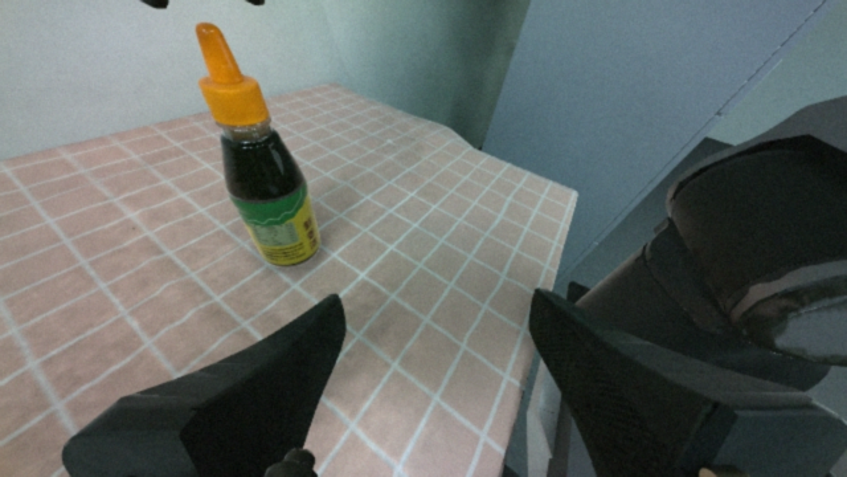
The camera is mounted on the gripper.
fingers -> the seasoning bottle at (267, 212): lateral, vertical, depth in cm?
12.3 cm left, 2.6 cm up and 8.3 cm forward
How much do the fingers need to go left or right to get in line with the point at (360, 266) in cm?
7.2 cm left
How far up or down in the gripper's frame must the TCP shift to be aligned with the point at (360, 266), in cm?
4.3 cm down
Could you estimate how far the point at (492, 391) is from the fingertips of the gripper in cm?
12.8 cm
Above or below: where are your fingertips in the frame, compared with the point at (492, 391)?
above
